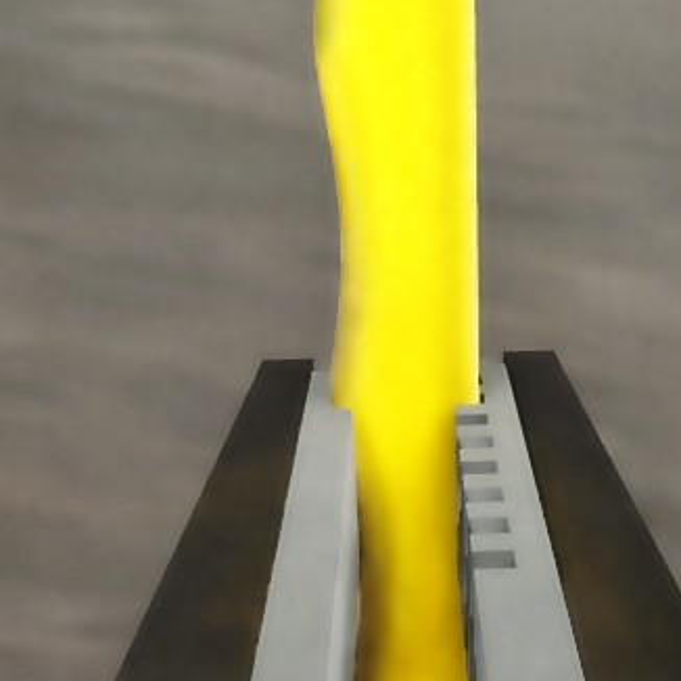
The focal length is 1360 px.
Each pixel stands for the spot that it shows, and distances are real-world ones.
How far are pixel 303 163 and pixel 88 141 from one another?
2.5cm

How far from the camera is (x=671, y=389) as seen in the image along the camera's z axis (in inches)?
6.65

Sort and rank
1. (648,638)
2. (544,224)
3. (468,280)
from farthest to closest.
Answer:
(544,224), (468,280), (648,638)

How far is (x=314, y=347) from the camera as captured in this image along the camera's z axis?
169mm

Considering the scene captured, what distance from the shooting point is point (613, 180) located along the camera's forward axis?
0.532 ft

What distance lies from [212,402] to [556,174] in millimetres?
51

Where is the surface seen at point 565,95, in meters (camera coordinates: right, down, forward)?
(0.026, -0.028, 0.160)

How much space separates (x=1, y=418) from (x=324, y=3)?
10.7 cm

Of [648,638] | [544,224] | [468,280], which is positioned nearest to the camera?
[648,638]

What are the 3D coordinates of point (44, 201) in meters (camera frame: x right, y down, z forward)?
(-0.035, -0.016, 0.166)

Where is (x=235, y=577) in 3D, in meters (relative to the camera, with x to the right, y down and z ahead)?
(-0.005, 0.011, 0.062)

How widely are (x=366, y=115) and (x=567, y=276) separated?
8.8 centimetres

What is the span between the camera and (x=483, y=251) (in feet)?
0.542

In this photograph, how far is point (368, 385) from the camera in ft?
0.282

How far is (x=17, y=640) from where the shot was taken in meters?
0.182

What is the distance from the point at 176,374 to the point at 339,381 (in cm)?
8.7

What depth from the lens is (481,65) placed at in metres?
0.159

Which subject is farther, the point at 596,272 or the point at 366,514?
the point at 596,272

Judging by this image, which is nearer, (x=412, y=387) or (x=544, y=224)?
(x=412, y=387)

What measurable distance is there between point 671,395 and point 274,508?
109 mm

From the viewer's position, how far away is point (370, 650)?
0.091 meters

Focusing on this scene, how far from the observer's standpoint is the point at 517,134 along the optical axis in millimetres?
161

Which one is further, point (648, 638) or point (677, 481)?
point (677, 481)
